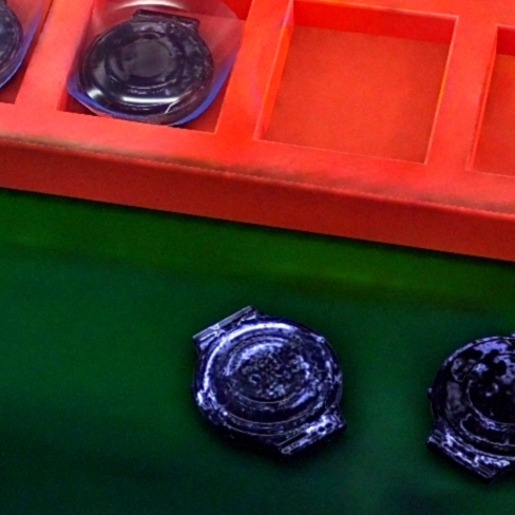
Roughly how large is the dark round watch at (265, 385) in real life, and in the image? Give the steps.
Real span ≈ 4.8 cm
Edge pixels: (205, 418), (333, 349)
Span in pixels = √((333 - 205)² + (418 - 349)²) = 145 px
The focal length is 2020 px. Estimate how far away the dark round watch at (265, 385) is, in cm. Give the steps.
Depth = focal length · real span / span in pixels = 2020 · 4.8 / 145 = 66.9 cm
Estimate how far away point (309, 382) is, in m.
0.641
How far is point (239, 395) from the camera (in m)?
0.640
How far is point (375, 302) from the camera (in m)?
0.671
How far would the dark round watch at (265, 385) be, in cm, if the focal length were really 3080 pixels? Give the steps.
Depth = focal length · real span / span in pixels = 3080 · 4.8 / 145 = 102.0 cm
